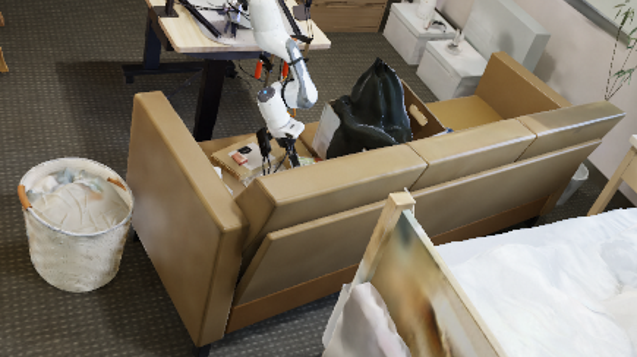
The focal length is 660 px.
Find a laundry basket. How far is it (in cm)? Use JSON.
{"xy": [59, 199], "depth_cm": 230.1}
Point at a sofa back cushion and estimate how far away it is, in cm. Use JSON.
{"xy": [492, 148], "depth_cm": 238.4}
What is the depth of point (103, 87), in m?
3.353
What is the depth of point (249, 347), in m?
2.405
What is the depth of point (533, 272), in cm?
204.9
